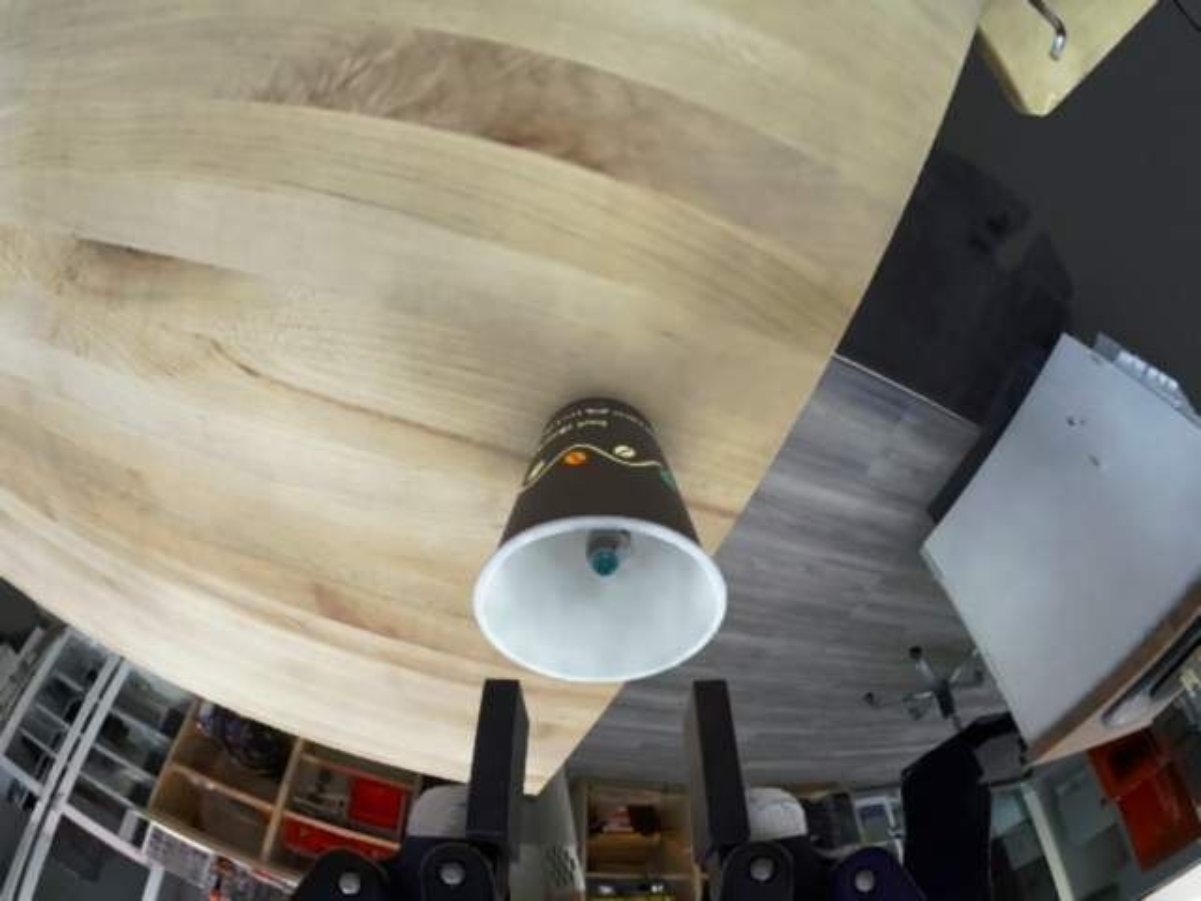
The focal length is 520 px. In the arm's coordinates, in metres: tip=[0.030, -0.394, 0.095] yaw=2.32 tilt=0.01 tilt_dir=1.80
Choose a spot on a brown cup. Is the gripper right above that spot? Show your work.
Brown cup: pixel (515, 610)
Going straight down, the gripper lands at: (603, 573)
Offset right in the image ≈ -0.035 m
Offset up in the image ≈ -0.056 m
Image right, in the arm's axes = (cos(yaw), sin(yaw)) = (cos(2.32), sin(2.32)) = (-0.681, 0.732)
Image up, in the arm's axes = (-sin(yaw), cos(yaw)) = (-0.732, -0.681)
Move = offset right * image right + offset up * image up = -0.035 * (-0.681, 0.732) + (-0.056) * (-0.732, -0.681) = (0.065, 0.013) m
Target = tip + move = (0.030, -0.394) + (0.065, 0.013) = (0.095, -0.381) m
Distance to move = sqrt(0.065^2 + 0.013^2) = 0.066 m
Lined up (within 0.02 m)? 0.066 >= 0.02, so no
